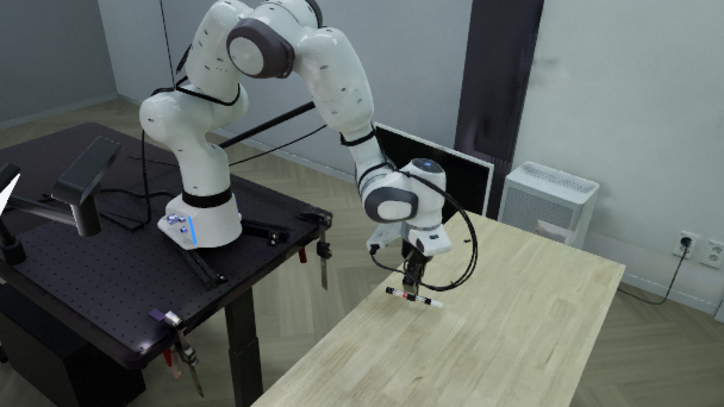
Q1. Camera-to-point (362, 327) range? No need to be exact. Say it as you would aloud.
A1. One hundred twenty centimetres

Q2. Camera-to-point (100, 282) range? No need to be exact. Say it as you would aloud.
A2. One hundred twenty centimetres

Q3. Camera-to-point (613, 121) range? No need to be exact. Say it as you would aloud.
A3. Two hundred twenty-three centimetres

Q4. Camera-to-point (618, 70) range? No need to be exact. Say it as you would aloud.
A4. Two hundred fourteen centimetres

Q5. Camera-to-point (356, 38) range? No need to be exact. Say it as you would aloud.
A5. Two hundred eighty-three centimetres

